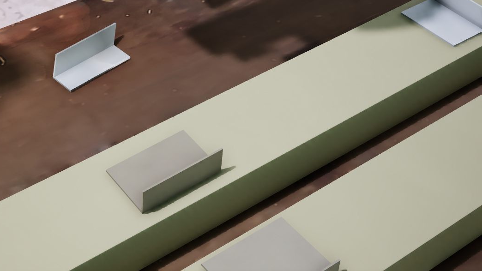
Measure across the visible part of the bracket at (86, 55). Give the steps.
Real size ≈ 3.4 cm
Endpoints: (79, 41), (98, 76)
Apparent size = √((98 - 79)² + (76 - 41)²) = 40 px
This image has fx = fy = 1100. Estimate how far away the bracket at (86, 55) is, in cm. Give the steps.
Distance = focal length · real size / apparent size = 1100 · 3.4 / 40 = 93.5 cm
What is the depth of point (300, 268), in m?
0.684
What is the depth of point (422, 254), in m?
0.717
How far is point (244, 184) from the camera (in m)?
0.755
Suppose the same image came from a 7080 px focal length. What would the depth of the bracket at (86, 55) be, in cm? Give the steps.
Distance = focal length · real size / apparent size = 7080 · 3.4 / 40 = 601.8 cm
